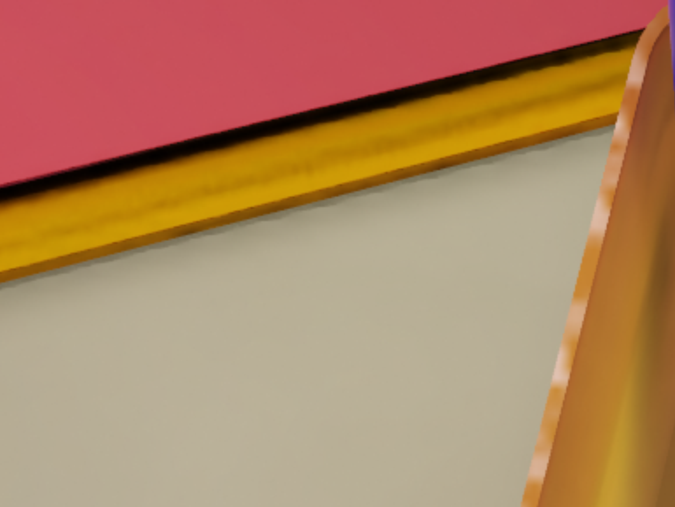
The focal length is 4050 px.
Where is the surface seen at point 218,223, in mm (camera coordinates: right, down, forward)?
(-16, -4, 560)

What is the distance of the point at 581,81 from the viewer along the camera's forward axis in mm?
560

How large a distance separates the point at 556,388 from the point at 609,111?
0.117 meters

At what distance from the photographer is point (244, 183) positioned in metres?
0.559

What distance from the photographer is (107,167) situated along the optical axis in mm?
562

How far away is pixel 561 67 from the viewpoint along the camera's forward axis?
0.561 meters

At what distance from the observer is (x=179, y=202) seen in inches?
22.00

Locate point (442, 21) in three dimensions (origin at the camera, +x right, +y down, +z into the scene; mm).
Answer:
(15, -32, 558)

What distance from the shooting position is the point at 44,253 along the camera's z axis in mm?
558

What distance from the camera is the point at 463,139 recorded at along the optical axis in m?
0.558

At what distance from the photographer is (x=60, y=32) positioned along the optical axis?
563mm

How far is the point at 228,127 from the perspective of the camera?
55.5 centimetres

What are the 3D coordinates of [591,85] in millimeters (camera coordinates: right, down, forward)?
(35, -23, 559)
